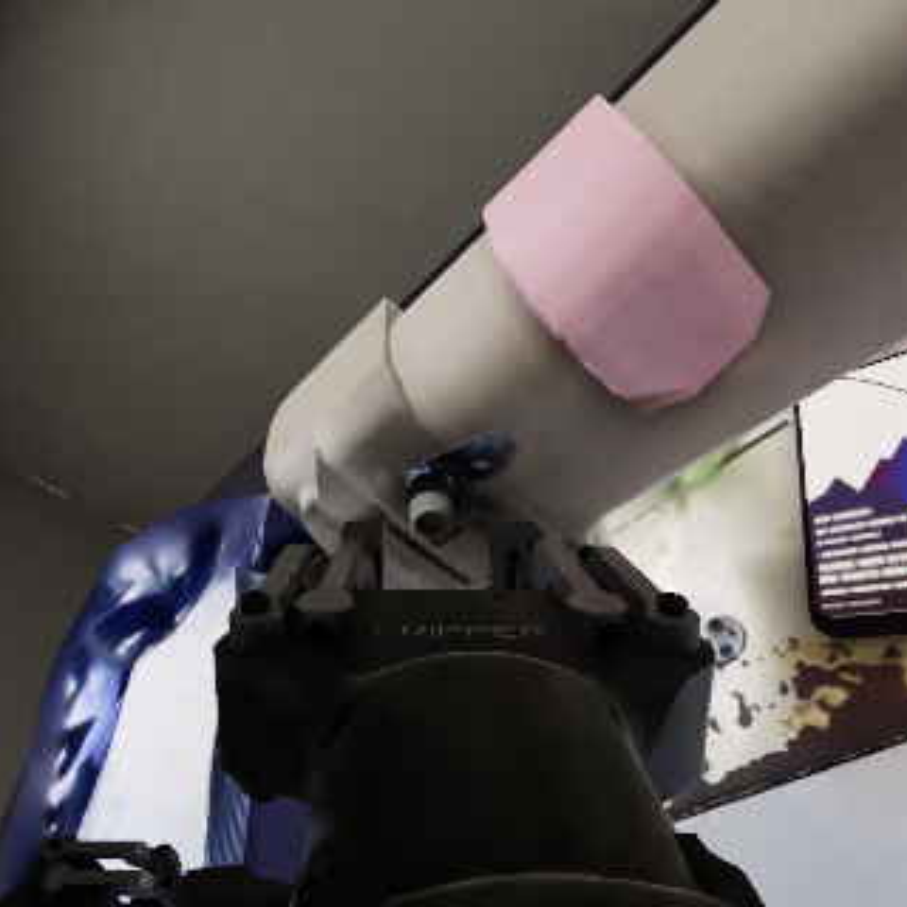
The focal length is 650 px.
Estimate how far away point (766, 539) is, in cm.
36.7
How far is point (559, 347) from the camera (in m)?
0.21
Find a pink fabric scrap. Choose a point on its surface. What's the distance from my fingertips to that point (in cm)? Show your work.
Where the fingertips would meet: at (434, 517), depth ~ 23.6 cm
Pink fabric scrap: at (636, 327), depth ~ 19.0 cm
Ahead = object depth - fingertip depth = 19.0 - 23.6 = -4.6 cm
Right of the fingertips ~ 5.7 cm
Down from the fingertips ~ -6.0 cm
Straight-line distance = sqrt(ahead**2 + right**2 + down**2) = sqrt((-4.6)**2 + 5.7**2 + (-6.0)**2) = 9.5 cm
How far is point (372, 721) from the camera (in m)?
0.09
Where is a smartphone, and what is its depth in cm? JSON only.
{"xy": [894, 471], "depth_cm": 32.5}
